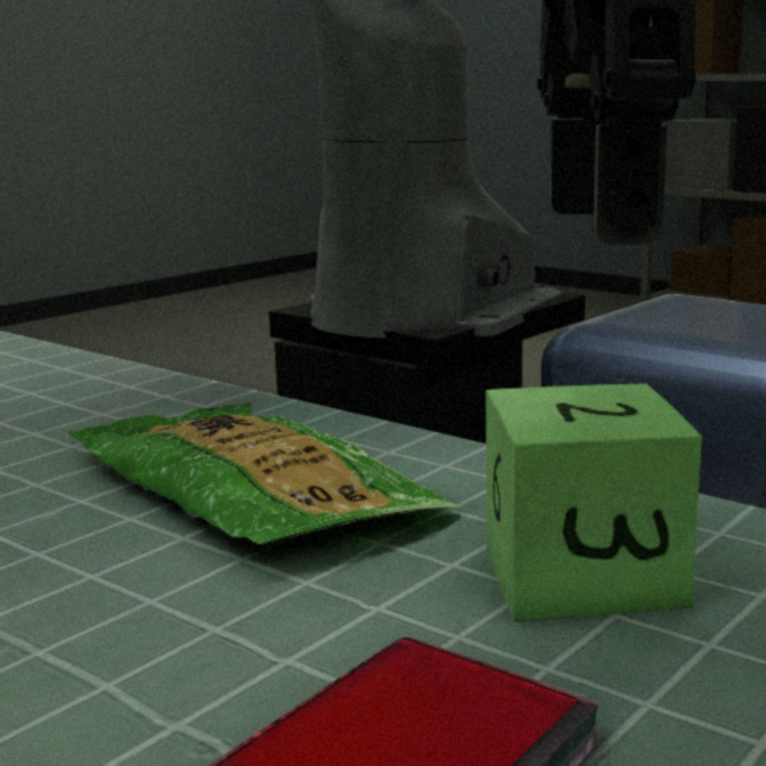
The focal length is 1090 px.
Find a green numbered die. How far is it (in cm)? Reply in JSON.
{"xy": [569, 487], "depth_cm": 39.7}
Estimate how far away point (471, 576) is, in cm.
44.6
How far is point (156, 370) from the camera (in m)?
0.76
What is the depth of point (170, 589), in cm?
43.4
